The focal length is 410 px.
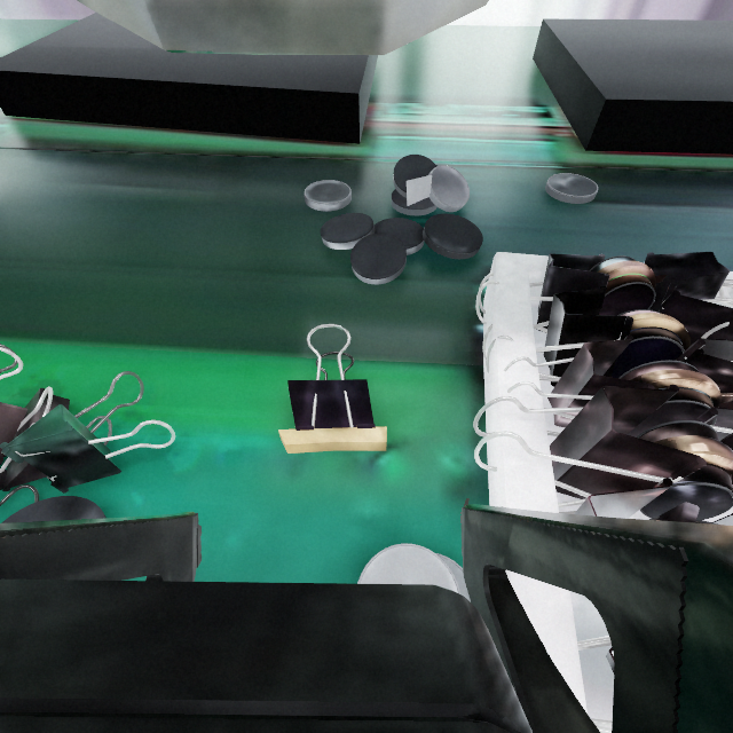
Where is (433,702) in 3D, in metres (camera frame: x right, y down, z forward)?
(0.003, 0.014, 0.017)

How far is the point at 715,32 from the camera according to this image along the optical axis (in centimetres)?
50.9

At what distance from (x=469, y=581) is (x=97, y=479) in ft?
0.591

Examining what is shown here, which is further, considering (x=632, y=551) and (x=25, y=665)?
(x=632, y=551)

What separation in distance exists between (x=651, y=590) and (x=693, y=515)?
117mm

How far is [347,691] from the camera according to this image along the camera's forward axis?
0.018m

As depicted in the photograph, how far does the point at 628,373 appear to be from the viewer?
0.177m

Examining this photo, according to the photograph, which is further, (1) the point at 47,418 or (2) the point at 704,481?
(1) the point at 47,418

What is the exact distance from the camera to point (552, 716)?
2.55 inches

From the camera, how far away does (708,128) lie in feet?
1.257

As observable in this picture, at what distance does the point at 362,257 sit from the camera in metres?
0.284

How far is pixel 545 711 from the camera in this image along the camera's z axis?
0.065 m

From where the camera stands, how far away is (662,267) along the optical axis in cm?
20.7

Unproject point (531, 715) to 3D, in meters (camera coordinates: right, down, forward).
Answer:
(0.026, 0.055, 0.065)

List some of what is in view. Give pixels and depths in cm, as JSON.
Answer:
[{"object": "black clip", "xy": [324, 417], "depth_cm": 20.3}, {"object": "disc", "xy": [383, 262], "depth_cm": 28.0}]

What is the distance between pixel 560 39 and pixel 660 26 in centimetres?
15.5

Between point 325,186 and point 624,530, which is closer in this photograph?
point 624,530

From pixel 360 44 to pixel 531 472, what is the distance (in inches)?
6.02
